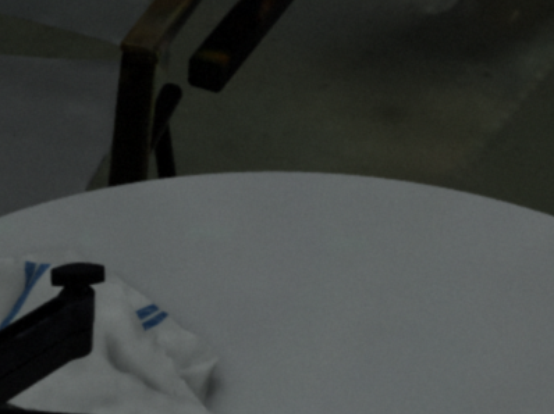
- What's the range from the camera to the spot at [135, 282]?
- 2.89 m
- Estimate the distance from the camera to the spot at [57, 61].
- 3.67 m
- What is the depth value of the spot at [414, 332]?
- 2.86 m
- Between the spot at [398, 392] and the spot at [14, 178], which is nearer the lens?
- the spot at [398, 392]
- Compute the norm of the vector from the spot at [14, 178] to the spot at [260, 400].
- 0.79 m
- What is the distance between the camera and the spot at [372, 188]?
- 3.01 m
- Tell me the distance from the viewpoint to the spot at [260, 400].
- 2.78 m
